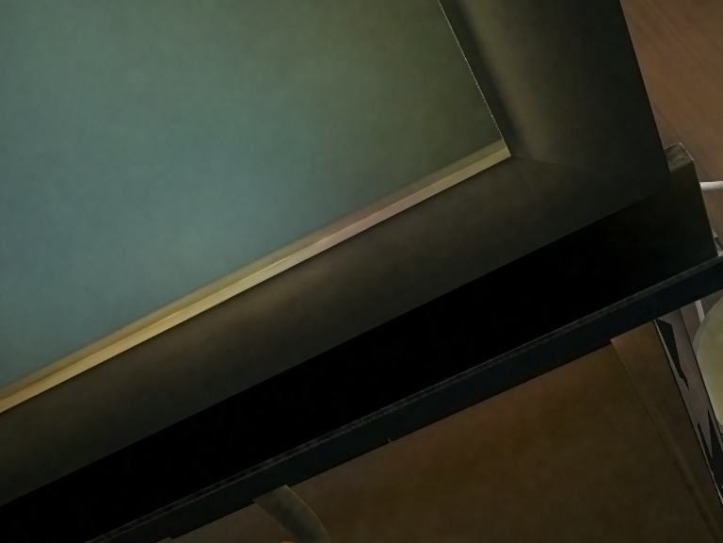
<question>Judging by depth only, is pixel (630, 492) nearer to the viewer than pixel (688, 174)? True or false?</question>
<answer>False.</answer>
<question>Judging by depth only, is pixel (559, 406) nearer to the viewer than pixel (703, 117)? True or false?</question>
<answer>True.</answer>
<question>Give the depth of pixel (26, 417) relative to the camera.</question>
<answer>49.0 cm.</answer>
<question>Guess how far pixel (534, 309) is from the lens.</question>
<answer>51.7 cm.</answer>
<question>Report the point-to-point distance between pixel (703, 117) and pixel (688, 174).</question>
<answer>143.5 cm.</answer>
<question>Say the depth of pixel (570, 314).</question>
<answer>52.6 cm.</answer>
<question>Pixel (26, 417) to pixel (559, 406), how far?</question>
<answer>103.7 cm.</answer>
